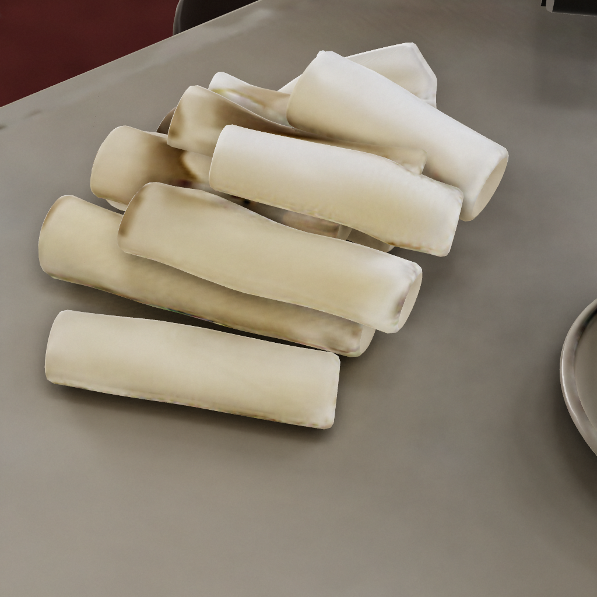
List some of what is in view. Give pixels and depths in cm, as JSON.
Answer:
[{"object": "roll", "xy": [162, 229], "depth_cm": 43.1}]

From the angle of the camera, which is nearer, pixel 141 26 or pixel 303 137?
pixel 303 137

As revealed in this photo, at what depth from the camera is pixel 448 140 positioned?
1.466 ft

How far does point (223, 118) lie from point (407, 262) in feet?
0.20

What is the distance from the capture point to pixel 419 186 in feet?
1.44

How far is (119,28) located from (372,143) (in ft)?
5.11

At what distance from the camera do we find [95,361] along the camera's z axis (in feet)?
1.41

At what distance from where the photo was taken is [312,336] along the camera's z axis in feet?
1.47

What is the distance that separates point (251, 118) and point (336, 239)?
0.04 metres

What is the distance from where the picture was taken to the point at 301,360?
1.427 feet

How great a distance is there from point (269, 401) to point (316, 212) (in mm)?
49

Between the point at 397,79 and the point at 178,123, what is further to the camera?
the point at 397,79

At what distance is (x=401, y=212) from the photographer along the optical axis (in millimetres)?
436

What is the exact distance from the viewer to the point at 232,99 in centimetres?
46.7

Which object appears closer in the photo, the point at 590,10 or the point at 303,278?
the point at 303,278

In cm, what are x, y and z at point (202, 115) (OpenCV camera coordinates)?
(-2.5, -4.7, 44.8)

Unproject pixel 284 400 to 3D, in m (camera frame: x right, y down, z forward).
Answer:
(-0.004, 0.025, 0.428)

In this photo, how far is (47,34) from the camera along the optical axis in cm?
194.4
